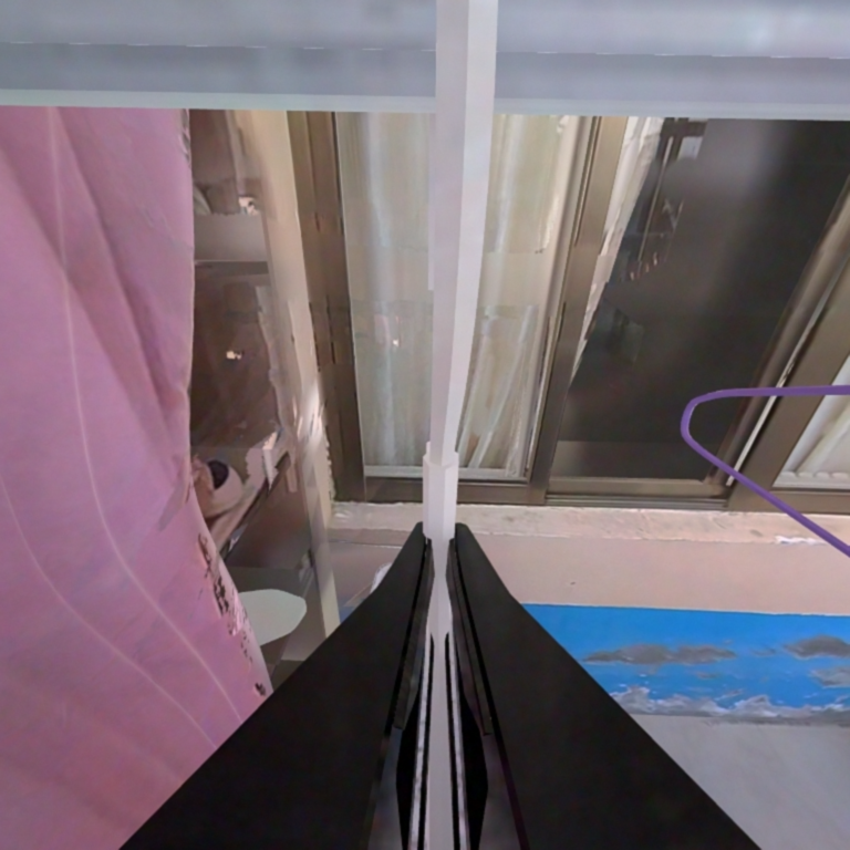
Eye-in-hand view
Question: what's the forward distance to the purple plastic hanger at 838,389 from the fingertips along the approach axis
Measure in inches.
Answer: 5.0 inches

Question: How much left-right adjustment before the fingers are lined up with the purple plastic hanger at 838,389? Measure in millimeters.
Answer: right 231 millimeters

